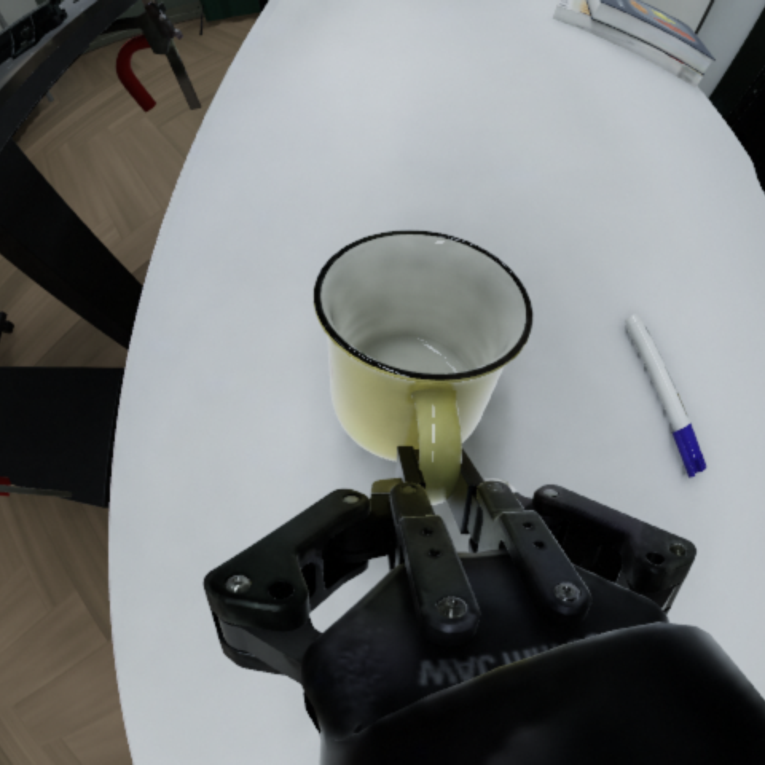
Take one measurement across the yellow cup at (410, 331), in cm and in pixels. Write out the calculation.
Real span ~ 11.8 cm
Opposite edges: (356, 442), (457, 237)
Span in the image = sqrt((457 - 356)**2 + (442 - 237)**2) = 229 px
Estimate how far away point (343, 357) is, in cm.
16.2
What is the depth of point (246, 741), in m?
0.185
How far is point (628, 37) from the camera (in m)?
0.397
